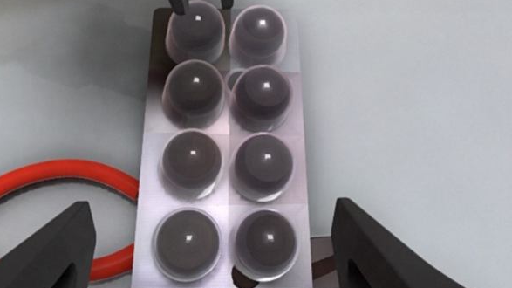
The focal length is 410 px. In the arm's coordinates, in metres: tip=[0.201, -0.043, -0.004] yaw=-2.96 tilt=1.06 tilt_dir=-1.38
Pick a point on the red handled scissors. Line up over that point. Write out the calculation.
Red handled scissors: pixel (73, 169)
Where the gripper would land: (217, 243)
Offset right in the image ≈ -0.061 m
Offset up in the image ≈ 0.035 m
Image right, in the arm's axes = (cos(yaw), sin(yaw)) = (cos(-2.96), sin(-2.96)) = (-0.984, -0.181)
Image up, in the arm's axes = (-sin(yaw), cos(yaw)) = (0.181, -0.984)
Move = offset right × image right + offset up × image up = -0.061 × (-0.984, -0.181) + 0.035 × (0.181, -0.984) = (0.066, -0.023) m
New position = tip + move = (0.201, -0.043) + (0.066, -0.023) = (0.267, -0.066) m
Distance to move = √(0.066² + (-0.023)²) = 0.070 m
Lined up already (within 0.02 m)? 0.070 ≥ 0.02, so no
